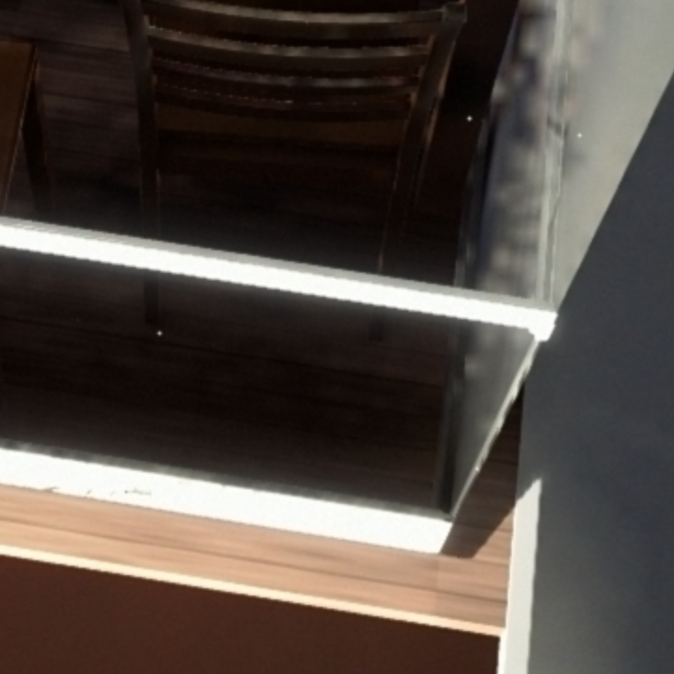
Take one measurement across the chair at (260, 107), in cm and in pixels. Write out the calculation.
Actual size ~ 41.5 cm
Opposite edges: (134, 88), (423, 133)
Size in the image = sqrt((423 - 134)**2 + (133 - 88)**2) = 292 px
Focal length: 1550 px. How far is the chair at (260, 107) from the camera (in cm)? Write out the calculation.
Depth = focal length * actual size / size in the image = 1550 * 41.5 / 292 = 220.3 cm
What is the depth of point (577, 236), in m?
1.603
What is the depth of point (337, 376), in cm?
261.2
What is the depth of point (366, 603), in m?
2.424
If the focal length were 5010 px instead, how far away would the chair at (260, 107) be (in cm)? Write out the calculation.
Depth = focal length * actual size / size in the image = 5010 * 41.5 / 292 = 712.0 cm
